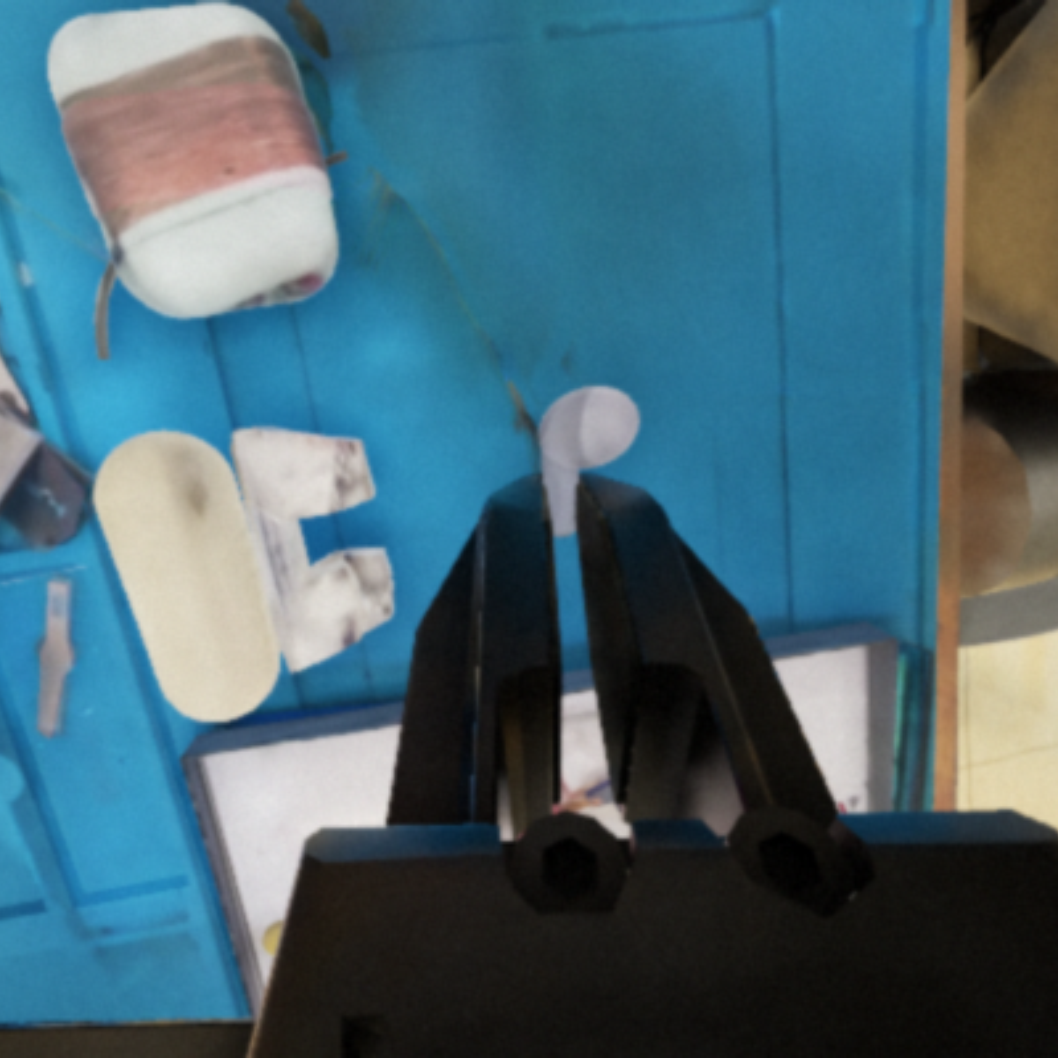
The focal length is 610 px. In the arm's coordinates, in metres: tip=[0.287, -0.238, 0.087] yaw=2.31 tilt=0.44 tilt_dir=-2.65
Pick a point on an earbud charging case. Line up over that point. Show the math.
Earbud charging case: at (154, 146)
Where the gripper would land: (525, 458)
Offset right in the picture ≈ -0.068 m
Offset up in the picture ≈ 0.062 m
Picture right, in the arm's axes = (cos(yaw), sin(yaw)) = (cos(2.31), sin(2.31)) = (-0.674, 0.739)
Picture up, in the arm's axes = (-sin(yaw), cos(yaw)) = (-0.739, -0.674)
Move = offset right * picture right + offset up * picture up = -0.068 * (-0.674, 0.739) + 0.062 * (-0.739, -0.674) = (0.000, -0.092) m
Goal = tip + move = (0.287, -0.238) + (0.000, -0.092) = (0.287, -0.330) m
Distance to move = sqrt(0.000^2 + (-0.092)^2) = 0.092 m
Already lined up (within 0.02 m)? 0.092 >= 0.02, so no
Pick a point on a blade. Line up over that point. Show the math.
Blade: at (59, 641)
Where the gripper would land: (525, 458)
Offset right in the picture ≈ -0.116 m
Offset up in the picture ≈ -0.038 m
Picture right, in the arm's axes = (cos(yaw), sin(yaw)) = (cos(2.31), sin(2.31)) = (-0.674, 0.739)
Picture up, in the arm's axes = (-sin(yaw), cos(yaw)) = (-0.739, -0.674)
Move = offset right * picture right + offset up * picture up = -0.116 * (-0.674, 0.739) + (-0.038) * (-0.739, -0.674) = (0.106, -0.060) m
Goal = tip + move = (0.287, -0.238) + (0.106, -0.060) = (0.393, -0.298) m
Distance to move = sqrt(0.106^2 + (-0.060)^2) = 0.122 m
Already lined up (within 0.02 m)? 0.122 >= 0.02, so no
